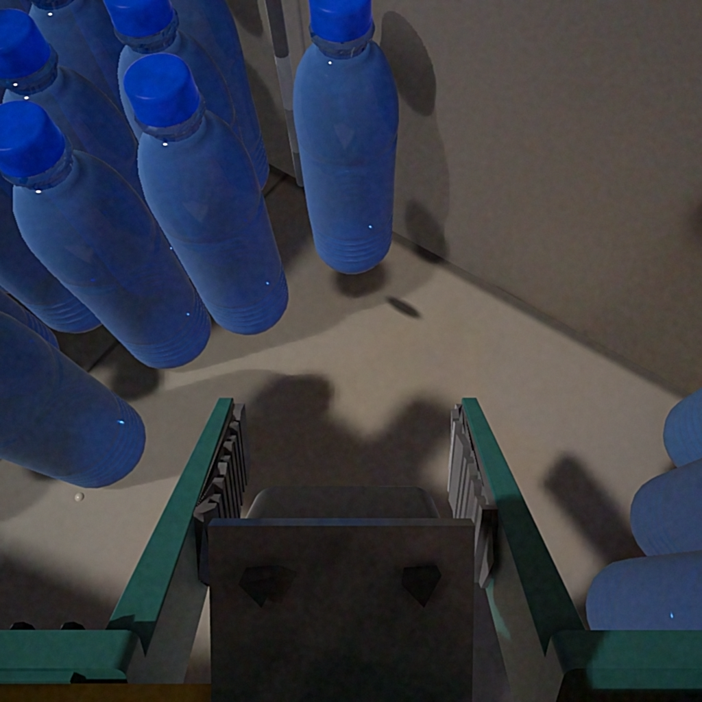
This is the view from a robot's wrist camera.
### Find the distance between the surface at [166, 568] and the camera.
About 10.4cm.

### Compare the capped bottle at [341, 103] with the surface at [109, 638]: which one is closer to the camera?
The surface at [109, 638].

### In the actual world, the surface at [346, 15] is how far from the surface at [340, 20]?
My estimate is 0.3cm.

